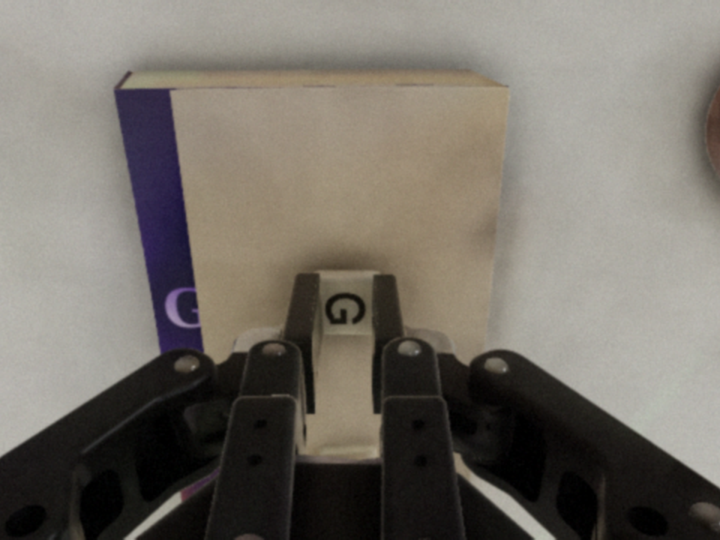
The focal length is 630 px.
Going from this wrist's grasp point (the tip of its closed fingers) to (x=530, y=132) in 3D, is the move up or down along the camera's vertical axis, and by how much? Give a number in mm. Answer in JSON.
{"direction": "up", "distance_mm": 54}

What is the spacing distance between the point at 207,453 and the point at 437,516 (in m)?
0.064

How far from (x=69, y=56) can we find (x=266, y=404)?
0.134m

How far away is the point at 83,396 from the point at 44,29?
5.27 inches

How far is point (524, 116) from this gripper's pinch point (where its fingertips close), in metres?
0.082

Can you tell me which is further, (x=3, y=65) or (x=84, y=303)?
(x=84, y=303)

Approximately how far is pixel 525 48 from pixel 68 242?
162 millimetres

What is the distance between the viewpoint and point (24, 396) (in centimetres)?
24.2

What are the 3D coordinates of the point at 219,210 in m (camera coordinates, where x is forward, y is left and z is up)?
(0.179, 0.040, 0.017)

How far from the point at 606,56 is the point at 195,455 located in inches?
6.34

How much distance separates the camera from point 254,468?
100 mm

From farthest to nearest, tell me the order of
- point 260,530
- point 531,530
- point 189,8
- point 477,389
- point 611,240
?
point 531,530
point 611,240
point 189,8
point 477,389
point 260,530

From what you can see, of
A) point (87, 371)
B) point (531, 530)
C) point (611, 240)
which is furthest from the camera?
point (531, 530)

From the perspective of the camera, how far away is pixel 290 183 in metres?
0.176

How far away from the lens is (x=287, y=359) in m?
0.136

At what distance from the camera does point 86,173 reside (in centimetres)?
20.4

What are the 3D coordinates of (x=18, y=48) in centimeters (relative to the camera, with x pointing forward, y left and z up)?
(18.7, 10.2, 6.6)

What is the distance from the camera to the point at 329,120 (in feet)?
0.551

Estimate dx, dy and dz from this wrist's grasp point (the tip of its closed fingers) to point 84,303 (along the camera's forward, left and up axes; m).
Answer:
(0.040, 0.094, -0.002)

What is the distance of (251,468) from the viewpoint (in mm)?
100

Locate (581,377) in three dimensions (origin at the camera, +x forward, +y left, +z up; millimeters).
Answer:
(242, -85, -41)

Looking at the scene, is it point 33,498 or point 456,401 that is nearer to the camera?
point 33,498

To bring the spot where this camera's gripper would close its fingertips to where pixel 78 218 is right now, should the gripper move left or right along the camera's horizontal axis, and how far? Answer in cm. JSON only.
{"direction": "left", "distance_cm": 9.0}

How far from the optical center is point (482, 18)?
0.607 ft

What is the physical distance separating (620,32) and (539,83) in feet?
0.087

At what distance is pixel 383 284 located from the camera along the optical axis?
17.3 cm
